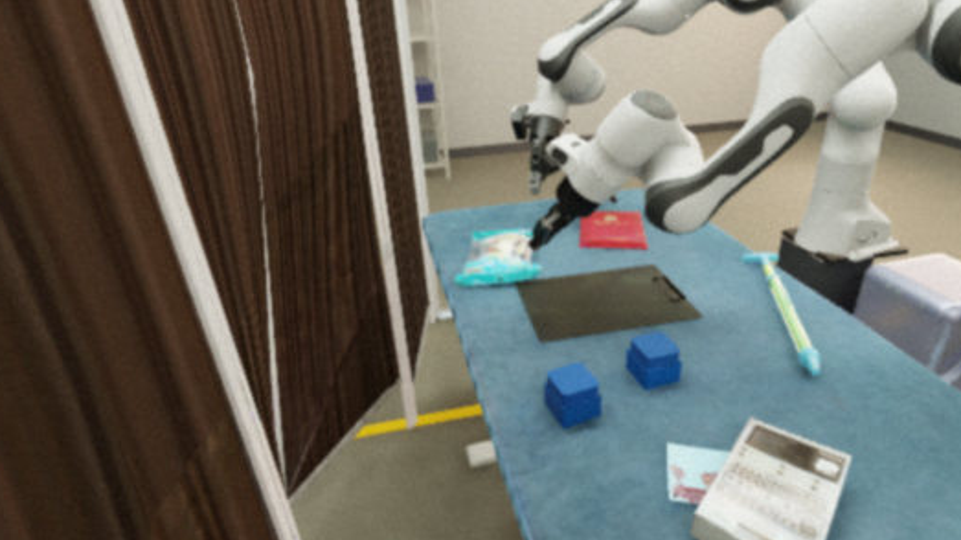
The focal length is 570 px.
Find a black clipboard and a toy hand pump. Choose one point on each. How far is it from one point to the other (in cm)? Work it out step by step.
Black clipboard: pixel (664, 300), depth ~ 110.0 cm
Toy hand pump: pixel (787, 313), depth ~ 101.1 cm
Gap in the image plane ~ 20.0 cm
Depth gap = 110.0 - 101.1 = 8.9 cm
Distance = sqrt(gap in the image plane**2 + depth gap**2) = sqrt(20.0**2 + 8.9**2) = 21.9 cm
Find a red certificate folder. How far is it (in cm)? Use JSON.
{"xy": [614, 236], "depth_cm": 136.0}
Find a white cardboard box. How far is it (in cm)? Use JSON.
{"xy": [783, 491], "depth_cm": 64.1}
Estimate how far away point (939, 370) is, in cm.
107.0
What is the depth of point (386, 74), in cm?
163.5
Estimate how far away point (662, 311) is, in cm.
106.5
